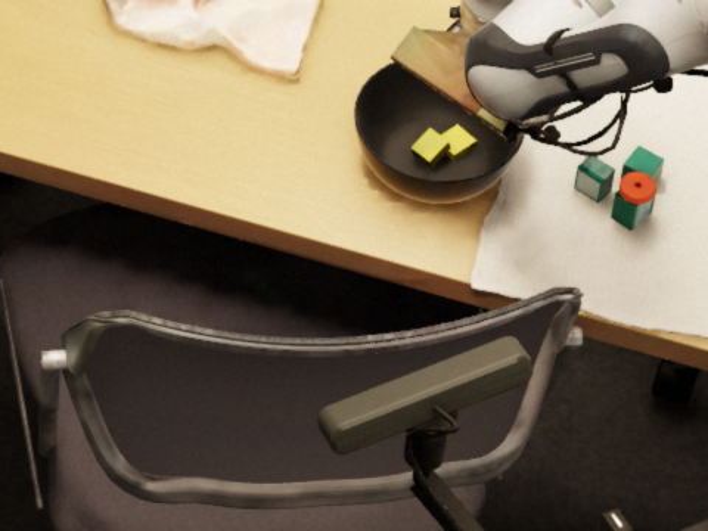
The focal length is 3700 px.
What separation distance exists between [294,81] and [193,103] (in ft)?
0.35

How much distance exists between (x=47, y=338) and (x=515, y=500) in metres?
1.05

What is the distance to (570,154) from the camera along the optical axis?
374.2 centimetres

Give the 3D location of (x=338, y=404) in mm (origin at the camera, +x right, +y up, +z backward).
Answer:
(-12, -111, -2933)

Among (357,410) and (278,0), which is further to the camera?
(278,0)

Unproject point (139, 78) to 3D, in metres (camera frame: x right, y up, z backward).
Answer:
(-0.219, 0.190, -3.771)

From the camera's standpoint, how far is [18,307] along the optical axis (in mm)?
3862

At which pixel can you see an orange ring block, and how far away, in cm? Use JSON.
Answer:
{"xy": [642, 188], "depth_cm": 365.4}

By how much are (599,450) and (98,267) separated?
1086 millimetres

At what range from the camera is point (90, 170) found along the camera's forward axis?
368.7cm

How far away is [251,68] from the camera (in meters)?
3.79

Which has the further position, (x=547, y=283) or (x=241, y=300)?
(x=241, y=300)

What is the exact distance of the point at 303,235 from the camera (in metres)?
3.65

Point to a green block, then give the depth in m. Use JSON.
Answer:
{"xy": [633, 216], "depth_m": 3.661}

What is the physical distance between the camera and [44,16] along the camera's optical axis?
12.522ft

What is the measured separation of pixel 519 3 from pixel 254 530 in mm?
670

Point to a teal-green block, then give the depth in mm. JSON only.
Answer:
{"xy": [598, 174], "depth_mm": 3680}

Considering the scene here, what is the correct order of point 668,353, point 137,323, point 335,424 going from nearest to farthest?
point 335,424 < point 137,323 < point 668,353

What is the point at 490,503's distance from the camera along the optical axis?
4708 millimetres

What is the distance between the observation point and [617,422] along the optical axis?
4807 mm

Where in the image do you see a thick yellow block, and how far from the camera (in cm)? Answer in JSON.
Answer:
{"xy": [431, 145], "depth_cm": 370.9}
